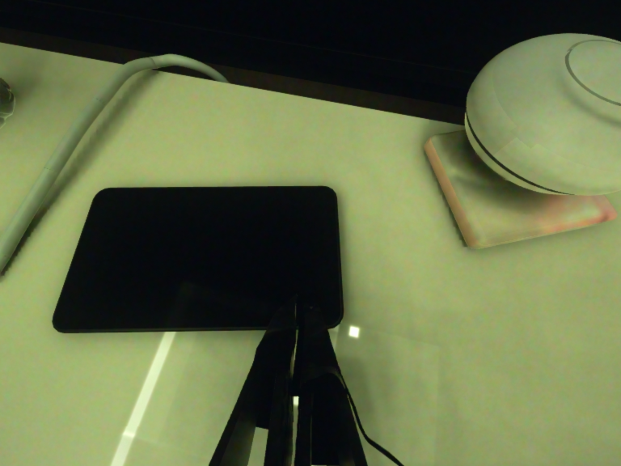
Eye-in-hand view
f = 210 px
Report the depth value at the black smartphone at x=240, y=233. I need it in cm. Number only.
12.8
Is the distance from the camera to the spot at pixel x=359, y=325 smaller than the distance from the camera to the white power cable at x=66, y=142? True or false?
true
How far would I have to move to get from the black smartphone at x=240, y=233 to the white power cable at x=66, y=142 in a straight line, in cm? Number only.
13.3
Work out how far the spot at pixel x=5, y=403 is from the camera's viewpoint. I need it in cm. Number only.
10.7
